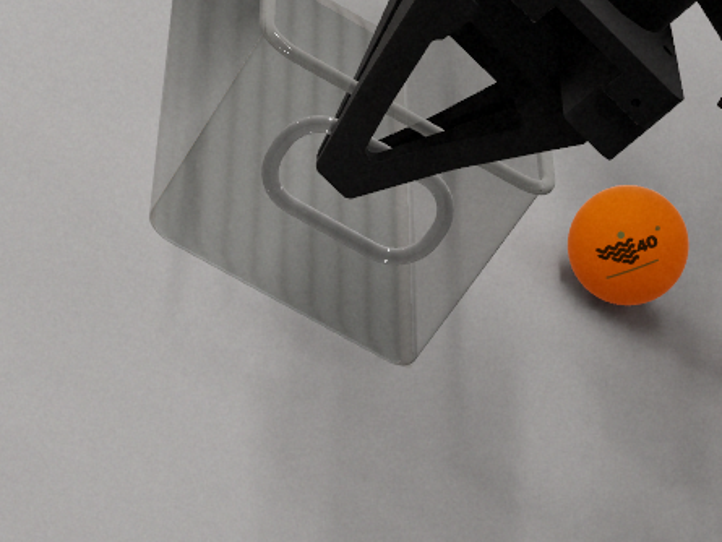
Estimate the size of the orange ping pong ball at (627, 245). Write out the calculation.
Actual size ~ 4.0 cm
Endpoints: (568, 245), (689, 245)
Size in the image = 689 - 568 = 121 px
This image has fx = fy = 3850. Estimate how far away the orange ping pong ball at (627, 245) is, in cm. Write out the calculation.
Depth = focal length * actual size / size in the image = 3850 * 4.0 / 121 = 127.3 cm
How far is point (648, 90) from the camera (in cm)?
103.7
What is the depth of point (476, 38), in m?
1.073
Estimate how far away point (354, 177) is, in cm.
110.4
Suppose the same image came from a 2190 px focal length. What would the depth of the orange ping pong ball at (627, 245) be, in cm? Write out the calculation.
Depth = focal length * actual size / size in the image = 2190 * 4.0 / 121 = 72.4 cm
